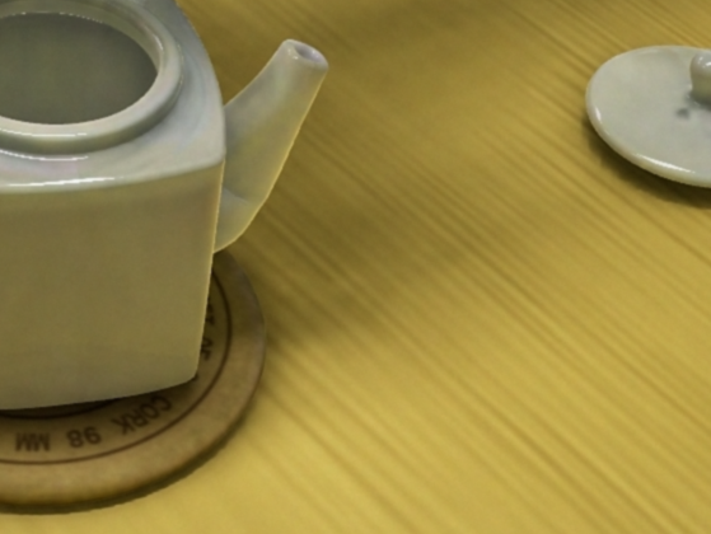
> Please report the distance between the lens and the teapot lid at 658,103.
about 48.4 cm
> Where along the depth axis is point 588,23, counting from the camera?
about 52.7 cm
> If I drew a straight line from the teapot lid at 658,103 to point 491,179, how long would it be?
about 4.7 cm
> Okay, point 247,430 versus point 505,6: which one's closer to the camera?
point 247,430
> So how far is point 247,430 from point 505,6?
about 17.7 cm
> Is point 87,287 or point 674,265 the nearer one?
point 87,287
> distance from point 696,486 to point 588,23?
about 16.6 cm
